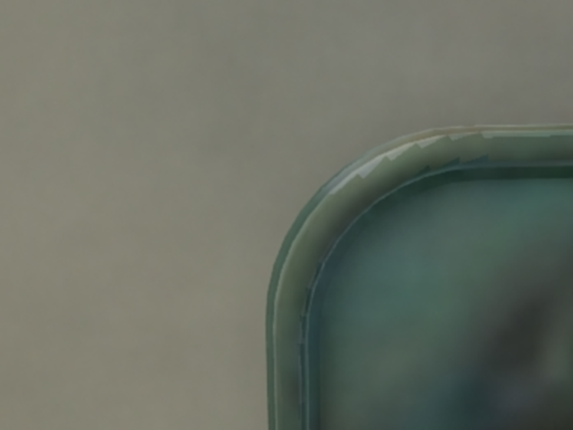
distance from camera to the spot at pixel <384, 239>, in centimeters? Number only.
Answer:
8.9
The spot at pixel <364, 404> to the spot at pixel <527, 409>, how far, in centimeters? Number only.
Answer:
2.6
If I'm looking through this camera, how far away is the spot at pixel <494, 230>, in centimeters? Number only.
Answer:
8.9
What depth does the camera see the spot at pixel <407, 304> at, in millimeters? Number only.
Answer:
89
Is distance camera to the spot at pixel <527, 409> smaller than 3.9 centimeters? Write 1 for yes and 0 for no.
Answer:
0
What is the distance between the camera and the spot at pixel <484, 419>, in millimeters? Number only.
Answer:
90
